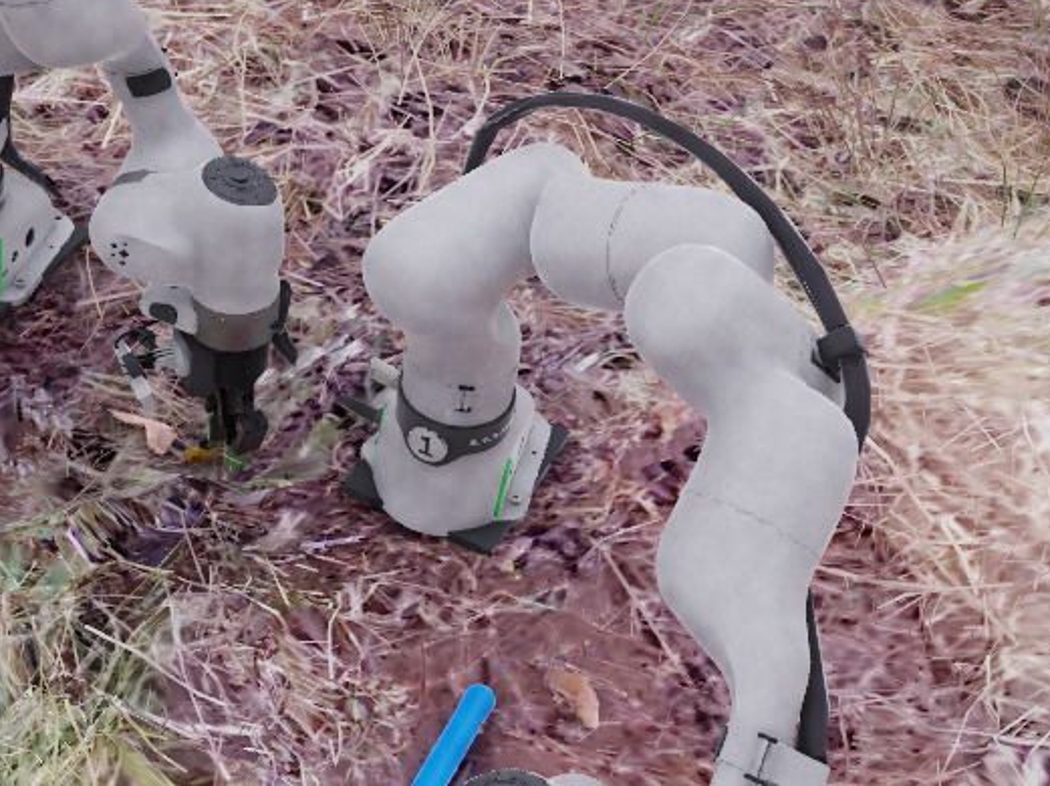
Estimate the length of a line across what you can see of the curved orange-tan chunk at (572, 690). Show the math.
Physical size ≈ 6.1 cm
Edges: (553, 669), (598, 717)
Size in pixels = √((598 − 553)² + (717 − 669)²) = 66 px
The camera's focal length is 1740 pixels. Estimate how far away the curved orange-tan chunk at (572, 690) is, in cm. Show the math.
Distance from the camera = focal length × physical size ÷ size in pixels = 1740 × 6.1 ÷ 66 = 160.8 cm
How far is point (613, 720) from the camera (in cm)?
161.7
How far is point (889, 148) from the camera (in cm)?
232.3
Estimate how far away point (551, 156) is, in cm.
157.5
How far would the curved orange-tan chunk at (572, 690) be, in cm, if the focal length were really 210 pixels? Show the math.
Distance from the camera = focal length × physical size ÷ size in pixels = 210 × 6.1 ÷ 66 = 19.4 cm
